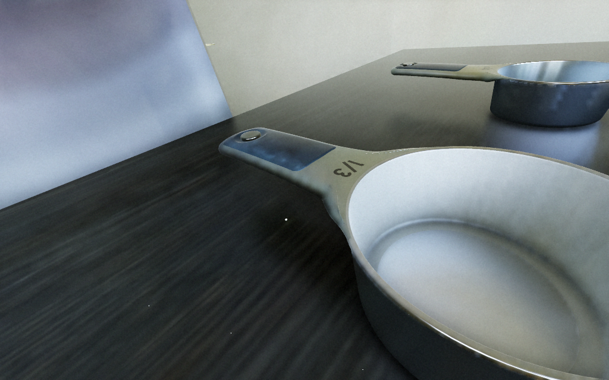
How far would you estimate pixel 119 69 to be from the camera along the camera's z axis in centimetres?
20.4

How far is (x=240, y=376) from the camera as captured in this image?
0.060 m

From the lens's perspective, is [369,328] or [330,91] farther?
[330,91]

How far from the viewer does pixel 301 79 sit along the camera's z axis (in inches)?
60.19

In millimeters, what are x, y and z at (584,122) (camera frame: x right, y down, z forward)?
(151, -37, 135)

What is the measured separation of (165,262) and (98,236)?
0.044 meters

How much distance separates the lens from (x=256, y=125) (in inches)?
8.24

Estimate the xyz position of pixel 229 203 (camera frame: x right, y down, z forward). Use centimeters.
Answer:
(-3.6, 0.7, 12.0)

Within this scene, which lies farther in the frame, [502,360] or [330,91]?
[330,91]

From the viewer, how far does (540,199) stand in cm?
7.2

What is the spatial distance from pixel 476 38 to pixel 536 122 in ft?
3.436

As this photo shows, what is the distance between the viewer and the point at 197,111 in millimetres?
234

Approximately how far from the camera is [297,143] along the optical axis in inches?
3.67

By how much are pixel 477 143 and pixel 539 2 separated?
3.453ft

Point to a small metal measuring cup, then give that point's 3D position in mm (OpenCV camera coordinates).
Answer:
(584, 91), at (140, -49, 126)

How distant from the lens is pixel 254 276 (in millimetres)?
84

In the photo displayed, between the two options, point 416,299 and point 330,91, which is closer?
point 416,299

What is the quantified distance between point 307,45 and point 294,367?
1.569m
